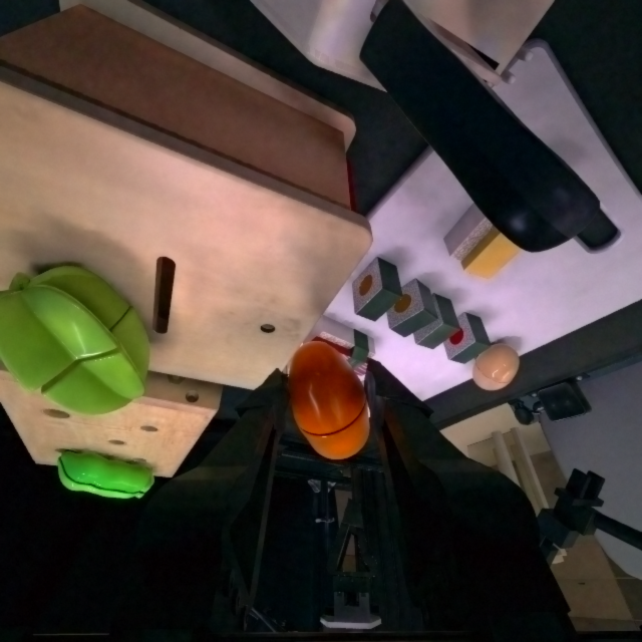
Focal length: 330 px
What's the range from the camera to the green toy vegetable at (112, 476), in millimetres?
Around 289 millimetres
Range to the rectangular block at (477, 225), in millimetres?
Around 221 millimetres
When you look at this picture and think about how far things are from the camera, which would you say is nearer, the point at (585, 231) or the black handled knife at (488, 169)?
The black handled knife at (488, 169)
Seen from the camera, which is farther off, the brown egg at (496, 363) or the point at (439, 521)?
The brown egg at (496, 363)
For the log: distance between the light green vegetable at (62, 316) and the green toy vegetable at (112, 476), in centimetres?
Around 23.7 centimetres
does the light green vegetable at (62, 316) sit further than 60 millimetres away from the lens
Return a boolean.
True
